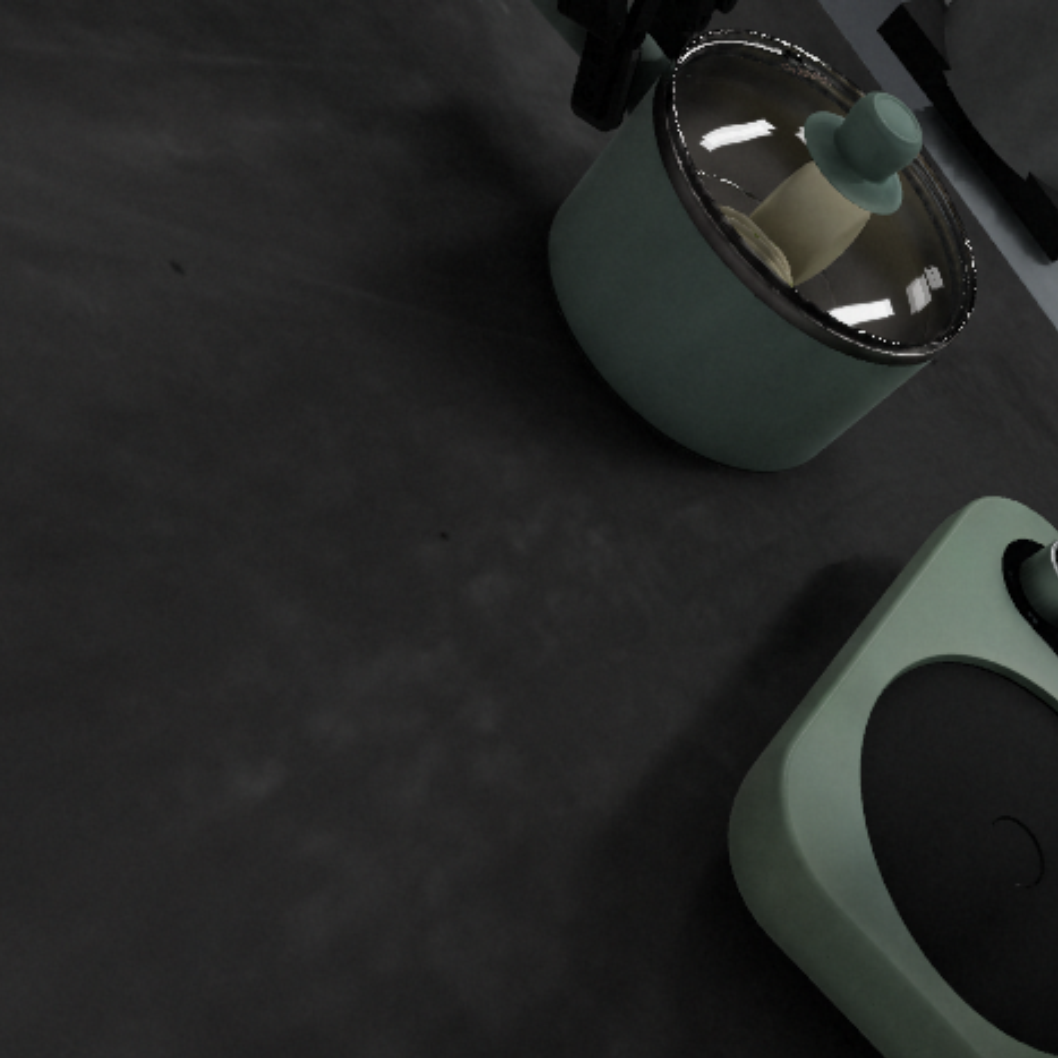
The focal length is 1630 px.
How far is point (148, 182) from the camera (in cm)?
56.1
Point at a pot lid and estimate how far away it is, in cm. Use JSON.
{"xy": [864, 241], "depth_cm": 62.4}
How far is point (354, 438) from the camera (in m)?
0.56
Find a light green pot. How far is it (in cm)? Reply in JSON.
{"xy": [775, 374], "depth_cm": 62.9}
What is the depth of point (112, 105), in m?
0.57
